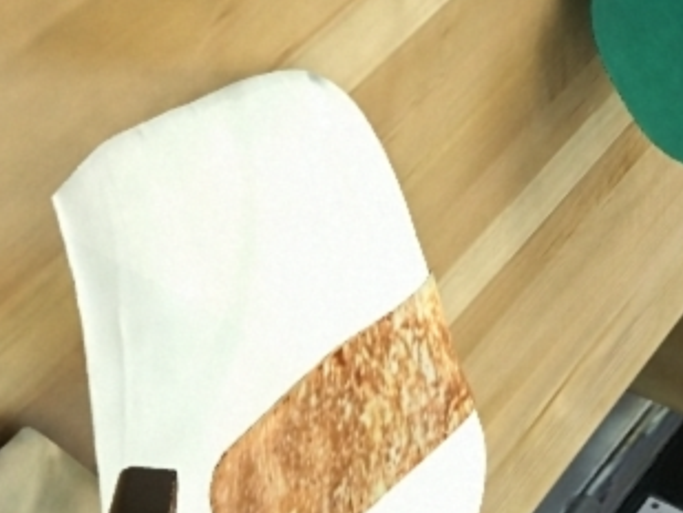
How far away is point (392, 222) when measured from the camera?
0.399 m

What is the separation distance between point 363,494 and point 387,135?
0.118 metres

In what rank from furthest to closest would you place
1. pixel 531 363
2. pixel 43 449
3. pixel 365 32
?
pixel 531 363, pixel 365 32, pixel 43 449

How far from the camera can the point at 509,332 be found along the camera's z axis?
528 mm

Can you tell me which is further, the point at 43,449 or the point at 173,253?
the point at 43,449

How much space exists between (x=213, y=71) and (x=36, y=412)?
0.099m

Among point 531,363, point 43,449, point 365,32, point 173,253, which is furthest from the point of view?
point 531,363

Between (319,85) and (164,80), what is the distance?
2.42 inches

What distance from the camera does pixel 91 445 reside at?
0.336m

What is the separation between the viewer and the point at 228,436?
0.909 ft

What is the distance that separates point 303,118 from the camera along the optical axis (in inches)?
13.68

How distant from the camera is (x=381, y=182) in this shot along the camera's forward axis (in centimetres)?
39.6

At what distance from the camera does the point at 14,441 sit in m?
0.300

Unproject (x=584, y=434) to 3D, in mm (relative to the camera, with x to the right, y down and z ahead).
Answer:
(124, 91, 643)

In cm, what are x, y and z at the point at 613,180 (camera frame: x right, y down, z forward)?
(12.0, -3.3, 56.2)

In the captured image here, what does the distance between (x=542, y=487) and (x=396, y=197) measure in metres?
0.262

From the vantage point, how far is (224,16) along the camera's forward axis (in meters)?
0.324

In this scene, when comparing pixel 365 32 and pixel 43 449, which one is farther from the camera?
pixel 365 32

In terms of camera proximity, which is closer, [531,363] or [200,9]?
[200,9]

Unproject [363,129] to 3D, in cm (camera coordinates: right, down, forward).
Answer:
(0.7, -3.9, 38.7)

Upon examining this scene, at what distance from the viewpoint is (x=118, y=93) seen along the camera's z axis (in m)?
0.302

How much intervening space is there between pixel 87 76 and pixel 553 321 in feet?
1.045

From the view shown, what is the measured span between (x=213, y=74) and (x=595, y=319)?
32.4 cm
